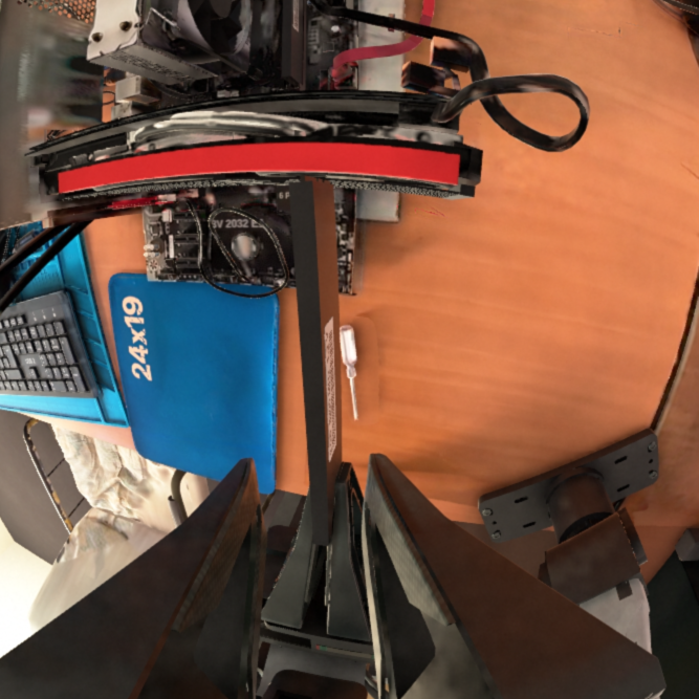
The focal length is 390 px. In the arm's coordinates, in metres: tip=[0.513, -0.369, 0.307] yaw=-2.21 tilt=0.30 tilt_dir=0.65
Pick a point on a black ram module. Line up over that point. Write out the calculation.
Black ram module: at (313, 257)
Going straight down, the gripper lands at: (385, 285)
Offset right in the image ≈ -0.005 m
Offset up in the image ≈ 0.051 m
Image right, in the arm's axes = (cos(yaw), sin(yaw)) = (cos(-2.21), sin(-2.21)) = (-0.597, -0.803)
Image up, in the arm's axes = (-sin(yaw), cos(yaw)) = (0.803, -0.597)
Move = offset right × image right + offset up × image up = -0.005 × (-0.597, -0.803) + 0.051 × (0.803, -0.597) = (0.044, -0.026) m
Target = tip + move = (0.513, -0.369) + (0.044, -0.026) = (0.557, -0.395) m
Length of the move = √(0.044² + (-0.026)²) = 0.051 m
Lined up before the move (within 0.02 m)? 0.051 ≥ 0.02, so no
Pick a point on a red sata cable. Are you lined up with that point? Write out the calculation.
Red sata cable: at (343, 58)
Going straight down, the gripper lands at: (385, 285)
Offset right in the image ≈ -0.019 m
Offset up in the image ≈ 0.164 m
Image right, in the arm's axes = (cos(yaw), sin(yaw)) = (cos(-2.21), sin(-2.21)) = (-0.597, -0.803)
Image up, in the arm's axes = (-sin(yaw), cos(yaw)) = (0.803, -0.597)
Move = offset right × image right + offset up × image up = -0.019 × (-0.597, -0.803) + 0.164 × (0.803, -0.597) = (0.143, -0.083) m
Target = tip + move = (0.513, -0.369) + (0.143, -0.083) = (0.656, -0.452) m
Length of the move = √(0.143² + (-0.083)²) = 0.165 m
Lined up (within 0.02 m)? 0.165 ≥ 0.02, so no
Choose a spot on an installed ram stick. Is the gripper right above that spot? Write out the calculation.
Installed ram stick: at (288, 42)
Going straight down, the gripper lands at: (385, 285)
Offset right in the image ≈ -0.054 m
Offset up in the image ≈ 0.184 m
Image right, in the arm's axes = (cos(yaw), sin(yaw)) = (cos(-2.21), sin(-2.21)) = (-0.597, -0.803)
Image up, in the arm's axes = (-sin(yaw), cos(yaw)) = (0.803, -0.597)
Move = offset right × image right + offset up × image up = -0.054 × (-0.597, -0.803) + 0.184 × (0.803, -0.597) = (0.180, -0.066) m
Target = tip + move = (0.513, -0.369) + (0.180, -0.066) = (0.693, -0.435) m
Length of the move = √(0.180² + (-0.066)²) = 0.192 m
Lined up (within 0.02 m)? 0.192 ≥ 0.02, so no
